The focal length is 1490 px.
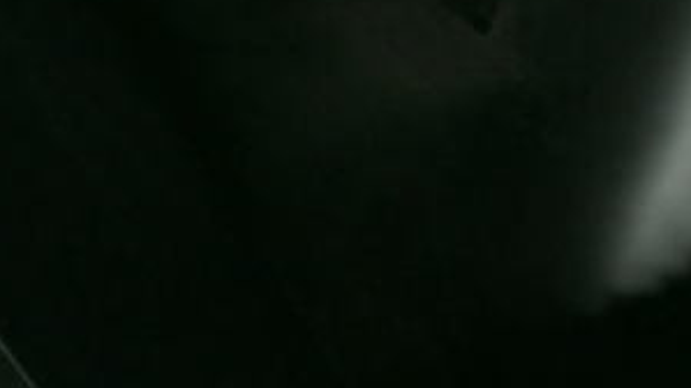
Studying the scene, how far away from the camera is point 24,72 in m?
0.201

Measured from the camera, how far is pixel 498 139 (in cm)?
23.8

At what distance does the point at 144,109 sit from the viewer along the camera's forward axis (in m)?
0.231

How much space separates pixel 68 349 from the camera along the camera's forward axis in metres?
0.184

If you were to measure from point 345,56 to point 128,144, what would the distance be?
3.7 cm

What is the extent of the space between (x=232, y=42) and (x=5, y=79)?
0.048m

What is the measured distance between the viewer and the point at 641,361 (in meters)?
0.256

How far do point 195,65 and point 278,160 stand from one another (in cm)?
2.1

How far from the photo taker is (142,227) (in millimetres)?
215

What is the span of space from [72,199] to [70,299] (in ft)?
0.053

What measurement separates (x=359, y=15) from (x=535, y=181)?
4.0cm

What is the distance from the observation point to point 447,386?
0.262m

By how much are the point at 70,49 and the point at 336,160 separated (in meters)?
0.049

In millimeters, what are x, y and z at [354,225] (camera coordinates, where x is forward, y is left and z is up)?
(248, -2, -5)

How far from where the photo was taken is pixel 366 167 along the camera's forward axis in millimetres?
243

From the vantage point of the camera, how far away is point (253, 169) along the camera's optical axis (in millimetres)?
245

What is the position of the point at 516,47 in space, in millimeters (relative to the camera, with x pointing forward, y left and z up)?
(231, -26, 23)

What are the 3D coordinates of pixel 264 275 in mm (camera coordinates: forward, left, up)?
(250, 14, -14)
